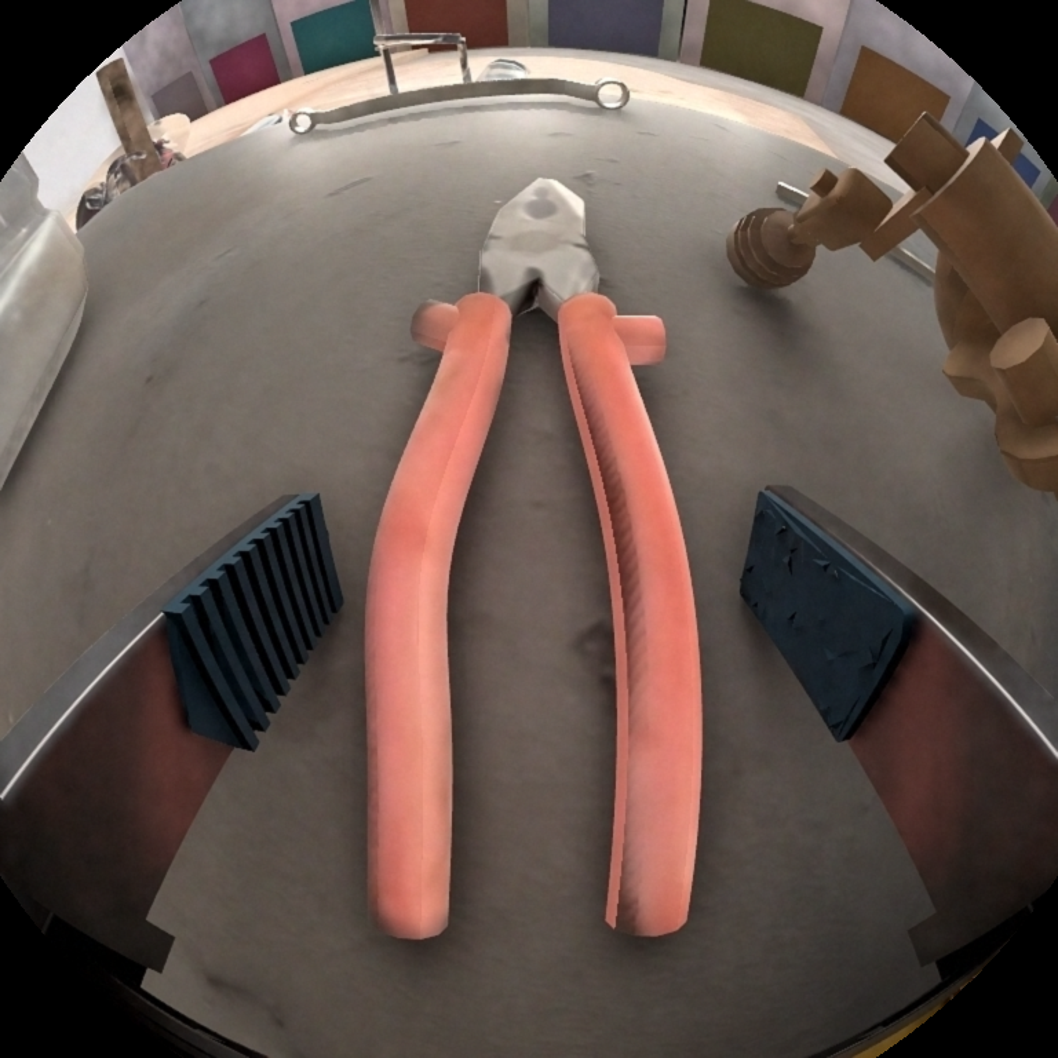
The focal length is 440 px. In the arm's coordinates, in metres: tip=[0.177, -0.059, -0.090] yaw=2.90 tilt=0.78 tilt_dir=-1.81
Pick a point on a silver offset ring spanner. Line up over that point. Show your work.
Silver offset ring spanner: at (413, 99)
Going straight down, the gripper lands at: (537, 561)
Error right in the picture ≈ -0.083 m
Error up in the picture ≈ 0.337 m
Picture right, in the arm's axes = (cos(yaw), sin(yaw)) = (cos(2.90), sin(2.90)) = (-0.971, 0.239)
Picture up, in the arm's axes = (-sin(yaw), cos(yaw)) = (-0.239, -0.971)
Move = error right · picture right + error up · picture up = -0.083 · (-0.971, 0.239) + 0.337 · (-0.239, -0.971) = (0.000, -0.347) m
New position = tip + move = (0.177, -0.059) + (0.000, -0.347) = (0.177, -0.406) m
Distance to move = √(0.000² + (-0.347)²) = 0.347 m
Already lined up (within 0.02 m)? 0.347 ≥ 0.02, so no
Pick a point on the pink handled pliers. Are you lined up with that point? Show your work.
Pink handled pliers: at (559, 263)
Going straight down, the gripper lands at: (537, 561)
Error right in the picture ≈ 0.008 m
Error up in the picture ≈ 0.078 m
Picture right, in the arm's axes = (cos(yaw), sin(yaw)) = (cos(2.90), sin(2.90)) = (-0.971, 0.239)
Picture up, in the arm's axes = (-sin(yaw), cos(yaw)) = (-0.239, -0.971)
Move = error right · picture right + error up · picture up = 0.008 · (-0.971, 0.239) + 0.078 · (-0.239, -0.971) = (-0.026, -0.074) m
New position = tip + move = (0.177, -0.059) + (-0.026, -0.074) = (0.151, -0.133) m
Distance to move = √((-0.026)² + (-0.074)²) = 0.078 m
Lined up (within 0.02 m)? 0.078 ≥ 0.02, so no
